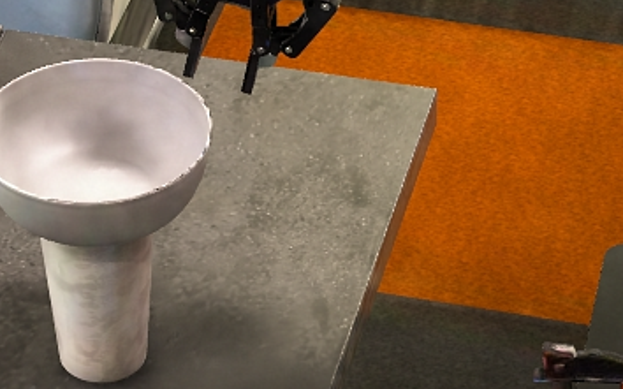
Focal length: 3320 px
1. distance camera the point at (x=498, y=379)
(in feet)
12.9
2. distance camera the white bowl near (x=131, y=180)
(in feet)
7.9
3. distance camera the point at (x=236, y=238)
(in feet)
8.6
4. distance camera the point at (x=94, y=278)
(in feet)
7.9
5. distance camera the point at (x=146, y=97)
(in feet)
8.0
